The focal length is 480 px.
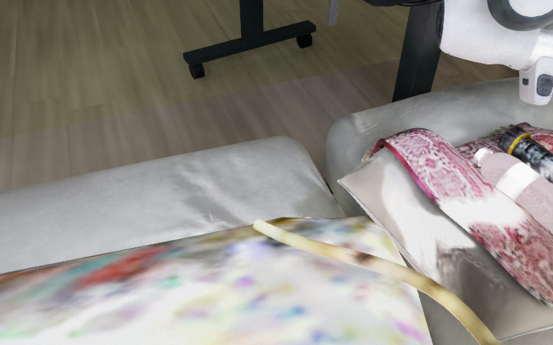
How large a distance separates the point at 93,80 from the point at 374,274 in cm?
200.1

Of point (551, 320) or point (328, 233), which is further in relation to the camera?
point (551, 320)

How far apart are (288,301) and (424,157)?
50.3 centimetres

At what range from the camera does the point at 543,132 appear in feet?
2.789

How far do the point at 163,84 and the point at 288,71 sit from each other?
53.8cm

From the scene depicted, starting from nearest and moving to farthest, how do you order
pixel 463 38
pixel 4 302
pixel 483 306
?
pixel 4 302
pixel 483 306
pixel 463 38

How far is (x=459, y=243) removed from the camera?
63.1 cm

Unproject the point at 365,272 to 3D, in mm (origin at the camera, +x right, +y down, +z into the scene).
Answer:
(51, 58, 278)

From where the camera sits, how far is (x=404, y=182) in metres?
0.699

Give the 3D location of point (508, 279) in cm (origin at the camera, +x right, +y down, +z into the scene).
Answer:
(28.7, 13.2, 59.4)

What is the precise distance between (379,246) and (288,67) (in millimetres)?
1888

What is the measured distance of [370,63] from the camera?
7.048 feet

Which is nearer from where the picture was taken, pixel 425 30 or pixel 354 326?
pixel 354 326

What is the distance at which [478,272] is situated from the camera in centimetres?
59.6

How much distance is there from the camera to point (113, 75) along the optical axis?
81.53 inches

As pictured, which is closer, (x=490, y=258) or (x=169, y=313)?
(x=169, y=313)

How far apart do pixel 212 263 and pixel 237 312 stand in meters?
0.051

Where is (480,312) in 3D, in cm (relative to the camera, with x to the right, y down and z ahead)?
(25.0, 17.2, 58.9)

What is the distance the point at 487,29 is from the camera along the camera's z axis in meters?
0.664

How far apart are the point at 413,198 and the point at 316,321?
18.96 inches

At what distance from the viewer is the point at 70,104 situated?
1.907 metres

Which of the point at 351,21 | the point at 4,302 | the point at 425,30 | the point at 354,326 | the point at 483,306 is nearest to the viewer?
the point at 354,326

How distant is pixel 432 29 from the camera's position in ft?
3.791
